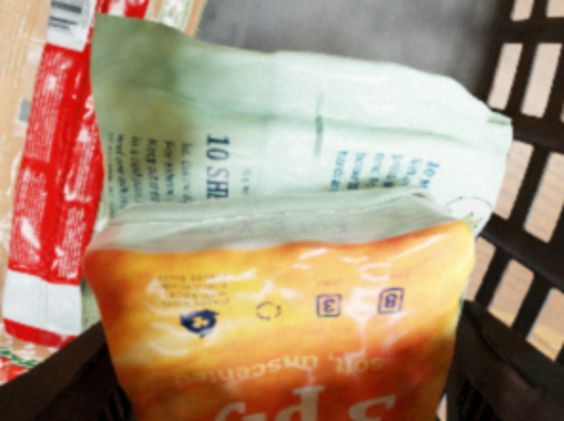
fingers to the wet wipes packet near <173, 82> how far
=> 2.1 in
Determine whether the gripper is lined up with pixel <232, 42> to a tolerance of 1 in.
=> No
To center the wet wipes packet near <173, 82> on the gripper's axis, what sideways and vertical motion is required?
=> Left by 0.8 in, up by 2.0 in
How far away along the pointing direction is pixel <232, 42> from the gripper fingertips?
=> 4.6 in
